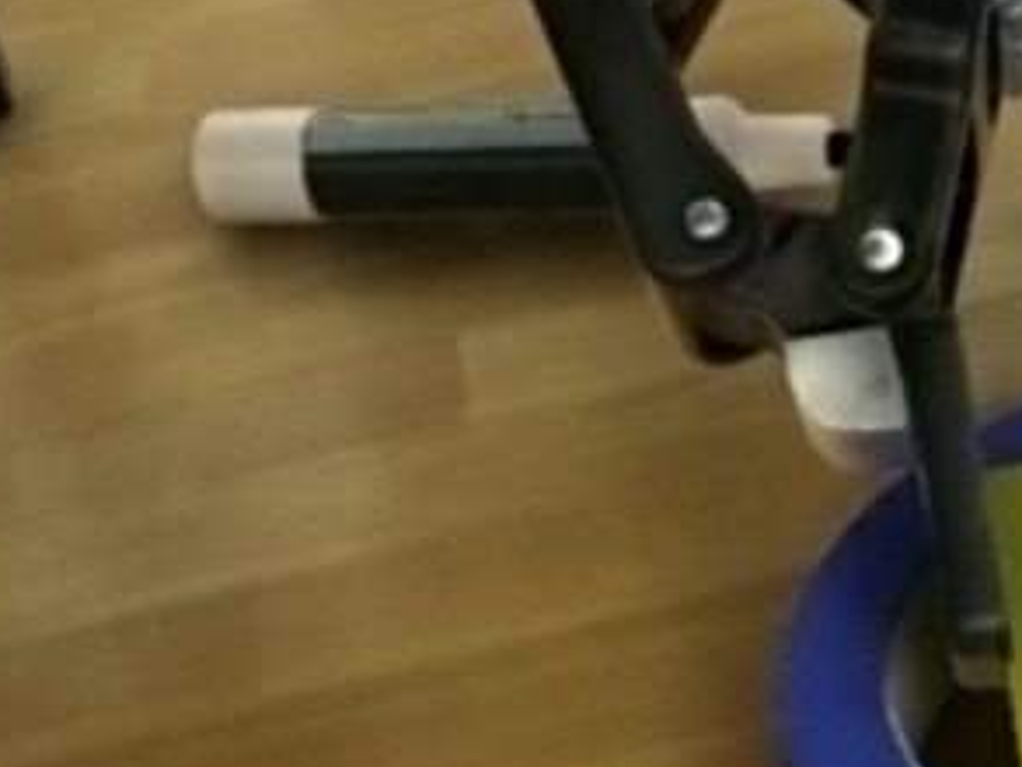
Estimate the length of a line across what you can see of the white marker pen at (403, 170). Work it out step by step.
True span: about 1.8 cm
Opposite edges: (402, 108), (405, 215)
Span in pixels = sqrt((405 - 402)^2 + (215 - 108)^2) = 107 px
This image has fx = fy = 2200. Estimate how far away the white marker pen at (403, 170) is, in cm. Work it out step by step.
Distance from the camera = focal length * true span / span in pixels = 2200 * 1.8 / 107 = 37.0 cm
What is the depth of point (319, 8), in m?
0.45
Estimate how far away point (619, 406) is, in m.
0.33
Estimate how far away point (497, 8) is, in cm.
43.7
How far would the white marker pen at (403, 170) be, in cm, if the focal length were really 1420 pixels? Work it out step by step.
Distance from the camera = focal length * true span / span in pixels = 1420 * 1.8 / 107 = 23.9 cm
